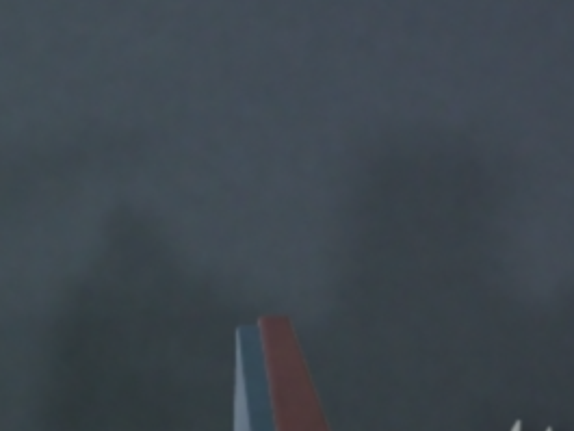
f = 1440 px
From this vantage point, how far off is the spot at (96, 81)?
I'd say 0.315 metres.

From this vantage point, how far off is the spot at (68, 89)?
I'd say 0.315 metres.

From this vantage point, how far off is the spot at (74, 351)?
I'd say 0.296 metres.

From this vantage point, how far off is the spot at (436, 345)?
I'd say 0.292 metres.

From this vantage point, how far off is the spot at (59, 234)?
I'd say 0.304 metres.

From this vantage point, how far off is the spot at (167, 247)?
I'd say 0.302 metres.

